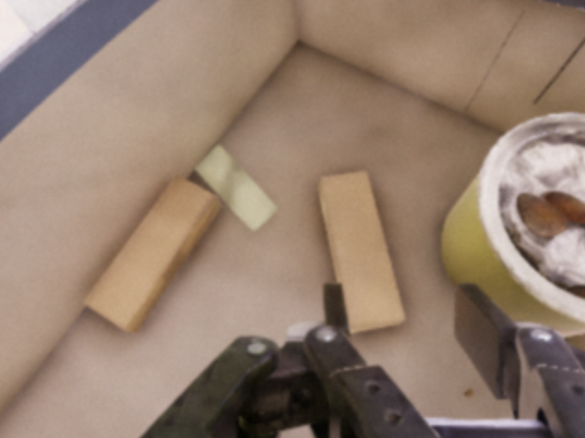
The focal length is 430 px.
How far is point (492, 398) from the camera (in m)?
0.190
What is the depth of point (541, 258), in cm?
17.8
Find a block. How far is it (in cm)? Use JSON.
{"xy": [350, 230], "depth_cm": 21.1}
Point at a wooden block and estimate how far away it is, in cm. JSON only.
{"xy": [175, 240], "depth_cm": 21.2}
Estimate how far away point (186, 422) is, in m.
0.084
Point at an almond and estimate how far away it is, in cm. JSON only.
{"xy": [539, 216], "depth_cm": 17.1}
